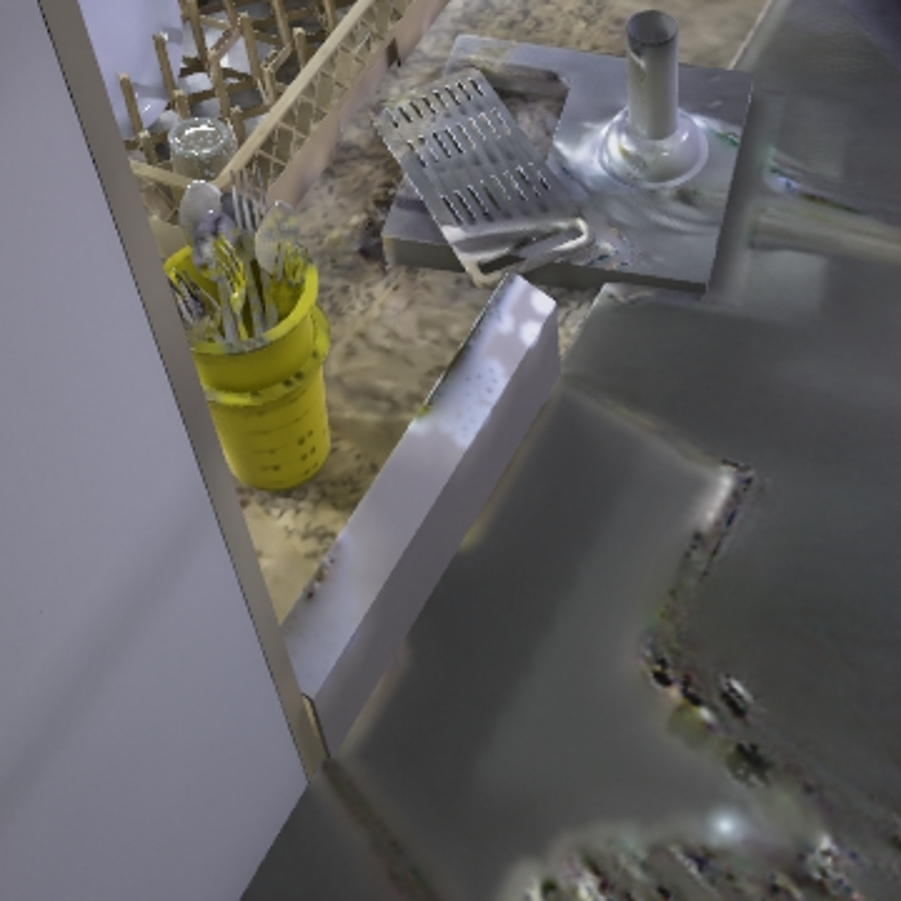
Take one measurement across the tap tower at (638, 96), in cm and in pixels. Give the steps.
Physical size ~ 13.2 cm
Opposite edges: (625, 46), (661, 187)
Size in pixels = sqrt((661 - 625)**2 + (187 - 46)**2) = 146 px
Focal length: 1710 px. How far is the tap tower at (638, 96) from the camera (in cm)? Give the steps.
Distance from the camera = focal length * physical size / size in pixels = 1710 * 13.2 / 146 = 154.6 cm
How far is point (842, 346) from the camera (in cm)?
141.4
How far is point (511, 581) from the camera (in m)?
1.279
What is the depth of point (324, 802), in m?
1.174
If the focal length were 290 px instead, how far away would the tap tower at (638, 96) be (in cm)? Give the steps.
Distance from the camera = focal length * physical size / size in pixels = 290 * 13.2 / 146 = 26.2 cm
